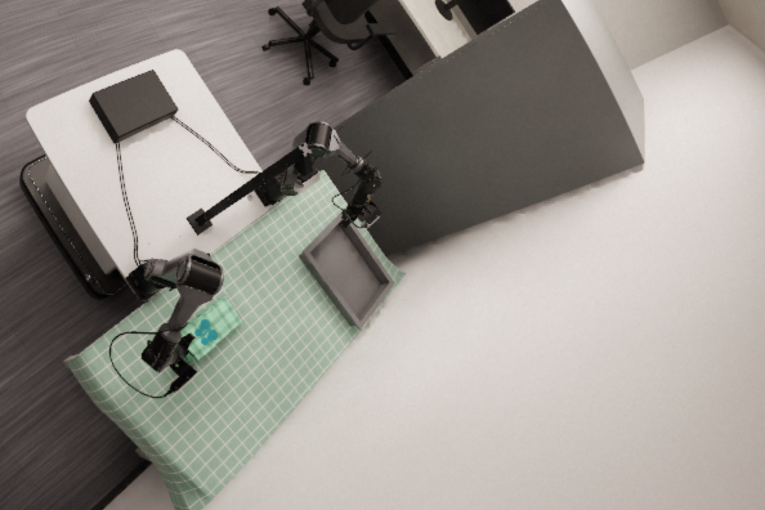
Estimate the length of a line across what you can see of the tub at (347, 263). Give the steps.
Real size ≈ 37.5 cm
Opposite edges: (320, 233), (376, 307)
Apparent size = √((376 − 320)² + (307 − 233)²) = 93 px
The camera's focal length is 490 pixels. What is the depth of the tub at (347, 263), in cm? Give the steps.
Depth = focal length × real size ÷ apparent size = 490 × 37.5 ÷ 93 = 197.6 cm
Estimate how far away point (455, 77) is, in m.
1.842
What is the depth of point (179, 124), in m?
1.645
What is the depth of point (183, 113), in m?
1.669
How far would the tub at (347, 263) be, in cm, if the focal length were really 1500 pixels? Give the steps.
Depth = focal length × real size ÷ apparent size = 1500 × 37.5 ÷ 93 = 604.8 cm
